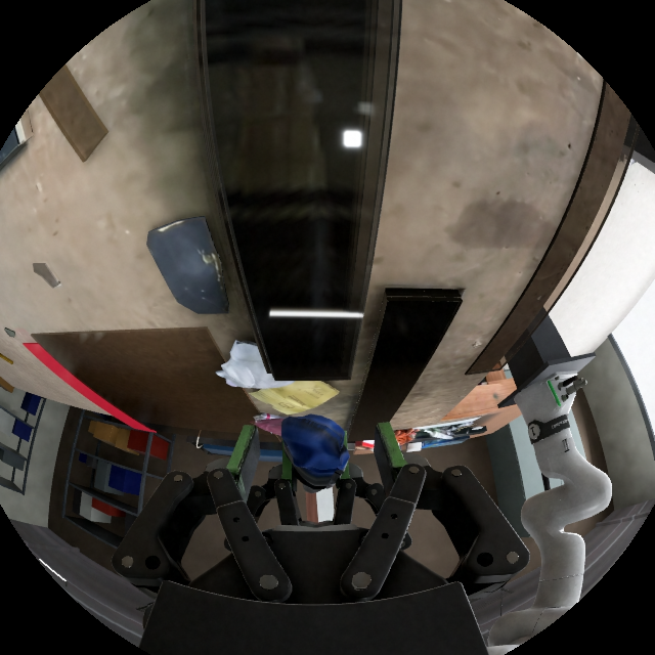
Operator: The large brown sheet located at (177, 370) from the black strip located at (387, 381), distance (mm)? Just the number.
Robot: 351
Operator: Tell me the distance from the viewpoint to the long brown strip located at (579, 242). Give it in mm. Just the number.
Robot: 190
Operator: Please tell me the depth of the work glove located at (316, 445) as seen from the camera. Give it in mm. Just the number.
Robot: 127
